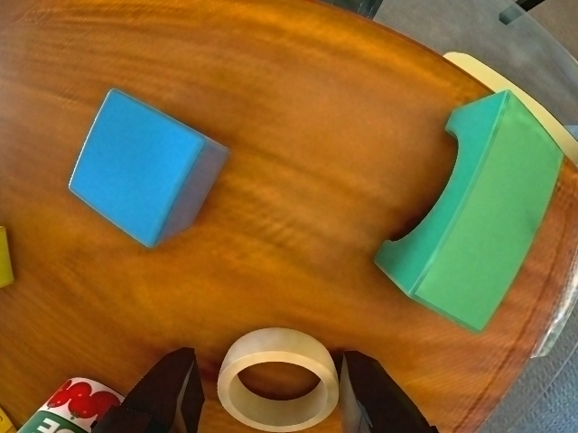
**Please tell me the depth of the spot at <26, 171> as seen from the camera.**
0.085 meters.

**Which of the spot at <155, 393> and the white ring at <289, 410> is at the front, depth-wise?**
The spot at <155, 393> is closer.

**Which one is less deep in the scene, the green arch block at <494, 202> or the spot at <248, 353>?**
Looks like the green arch block at <494, 202>.

**I'd like the distance from the camera to the spot at <116, 202>.**
Roughly 0.058 meters from the viewpoint.

**The spot at <83, 123> or the spot at <91, 153>: which one is nearer the camera?**
Closer: the spot at <91, 153>

**Check whether the distance from the camera to the blue cube at <159, 182> is below 0.04 meters. (Y/N)**
N

